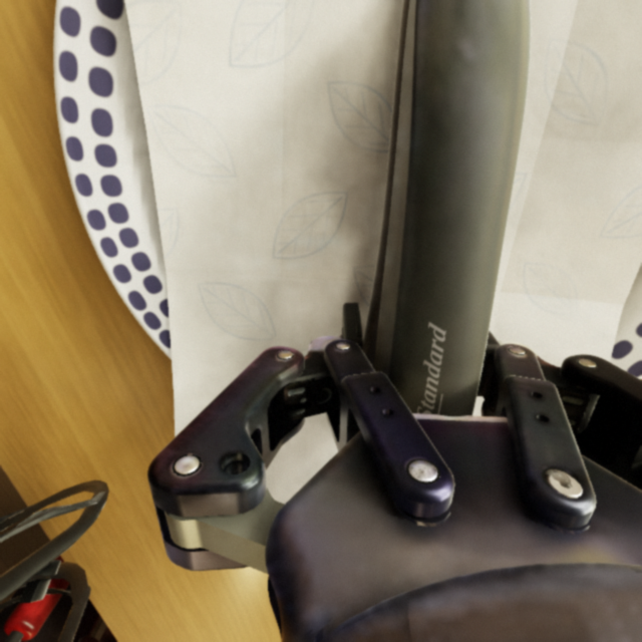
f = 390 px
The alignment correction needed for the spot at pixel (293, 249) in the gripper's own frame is 4.9 cm to the left and 3.1 cm up.
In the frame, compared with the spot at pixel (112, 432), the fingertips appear higher.
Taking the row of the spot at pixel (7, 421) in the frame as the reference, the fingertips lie above it.
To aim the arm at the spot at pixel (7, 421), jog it 21.7 cm to the left and 7.4 cm down.
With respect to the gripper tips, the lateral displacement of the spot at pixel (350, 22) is 2.7 cm to the left.
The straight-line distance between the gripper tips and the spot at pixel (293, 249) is 5.8 cm.
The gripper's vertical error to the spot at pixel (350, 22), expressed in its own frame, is 10.9 cm up.
